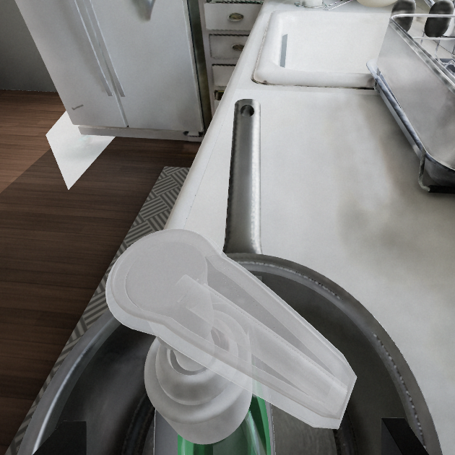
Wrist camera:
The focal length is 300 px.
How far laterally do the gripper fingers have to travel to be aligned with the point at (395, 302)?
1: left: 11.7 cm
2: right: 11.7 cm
2: right: 11.7 cm
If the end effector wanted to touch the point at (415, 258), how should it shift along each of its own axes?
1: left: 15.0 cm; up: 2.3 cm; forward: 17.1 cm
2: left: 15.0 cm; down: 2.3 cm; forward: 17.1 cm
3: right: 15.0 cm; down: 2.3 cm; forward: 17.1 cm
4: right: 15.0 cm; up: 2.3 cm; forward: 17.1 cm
4: right: 15.0 cm; up: 2.3 cm; forward: 17.1 cm
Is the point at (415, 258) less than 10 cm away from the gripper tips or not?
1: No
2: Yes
1: No
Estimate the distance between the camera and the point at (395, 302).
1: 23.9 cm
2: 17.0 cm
1: 23.9 cm
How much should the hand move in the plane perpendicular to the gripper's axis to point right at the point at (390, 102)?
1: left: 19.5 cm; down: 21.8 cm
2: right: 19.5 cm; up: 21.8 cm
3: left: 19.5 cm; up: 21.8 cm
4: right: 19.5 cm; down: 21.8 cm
2: right: 19.5 cm; up: 21.8 cm
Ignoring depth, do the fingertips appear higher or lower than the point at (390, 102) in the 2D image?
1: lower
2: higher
1: lower
